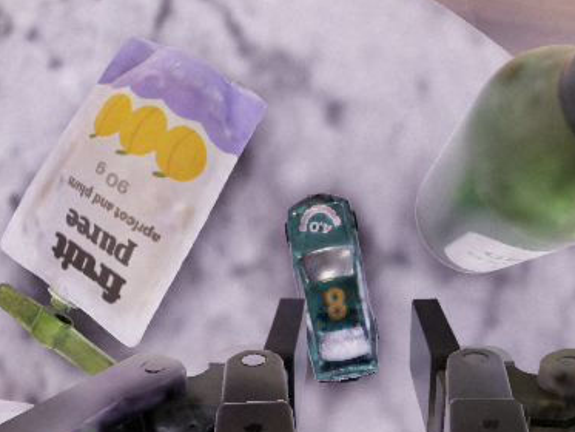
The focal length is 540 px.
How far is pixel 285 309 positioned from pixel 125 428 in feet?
0.172

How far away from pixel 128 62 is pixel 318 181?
9.5 cm

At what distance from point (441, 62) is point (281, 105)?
0.072 m

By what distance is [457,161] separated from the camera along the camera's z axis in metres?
0.128

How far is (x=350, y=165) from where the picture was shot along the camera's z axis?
0.701 ft

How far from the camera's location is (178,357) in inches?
8.11

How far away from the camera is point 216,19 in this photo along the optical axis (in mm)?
231

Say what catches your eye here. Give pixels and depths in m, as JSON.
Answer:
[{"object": "green sauce bottle", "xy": [497, 173], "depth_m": 0.107}, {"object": "green toy car", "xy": [319, 238], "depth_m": 0.196}, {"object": "snack package", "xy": [154, 153], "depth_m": 0.193}]

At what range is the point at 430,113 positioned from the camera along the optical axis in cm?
21.5

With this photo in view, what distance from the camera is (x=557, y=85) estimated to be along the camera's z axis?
0.090 meters

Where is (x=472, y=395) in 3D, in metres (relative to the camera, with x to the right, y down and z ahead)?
(0.031, 0.031, 0.085)

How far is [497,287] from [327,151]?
0.288 feet

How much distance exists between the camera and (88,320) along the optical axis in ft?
0.695

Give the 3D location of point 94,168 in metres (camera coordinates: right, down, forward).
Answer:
(-0.074, -0.017, 0.195)

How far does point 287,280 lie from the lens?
0.682 ft
